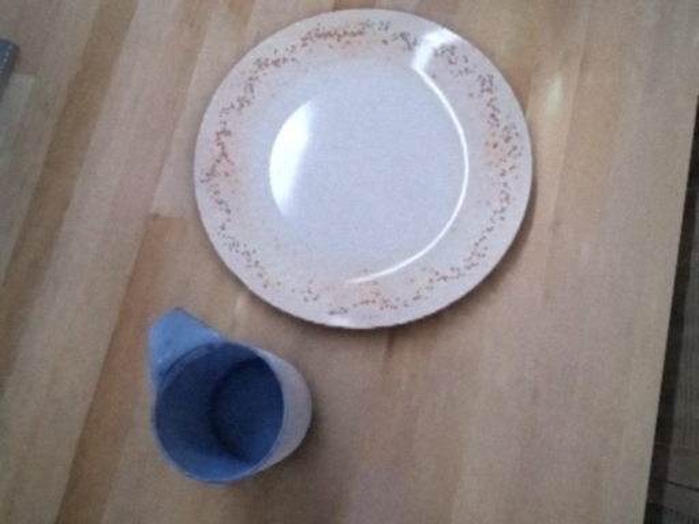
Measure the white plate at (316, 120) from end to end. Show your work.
Physical size: about 25.4 cm
Edges: (193, 169), (532, 169)
Apparent size = 532 - 193 = 339 px
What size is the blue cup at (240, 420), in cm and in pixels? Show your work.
Physical size: about 10.3 cm
Edges: (150, 375), (295, 448)
Apparent size = sqrt((295 - 150)^2 + (448 - 375)^2) = 162 px
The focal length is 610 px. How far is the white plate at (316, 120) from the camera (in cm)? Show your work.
Distance from the camera = focal length * physical size / apparent size = 610 * 25.4 / 339 = 45.7 cm
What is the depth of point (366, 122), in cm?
48.5
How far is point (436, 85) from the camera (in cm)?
48.3
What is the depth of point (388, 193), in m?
0.470
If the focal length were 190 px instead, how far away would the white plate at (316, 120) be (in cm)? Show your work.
Distance from the camera = focal length * physical size / apparent size = 190 * 25.4 / 339 = 14.2 cm
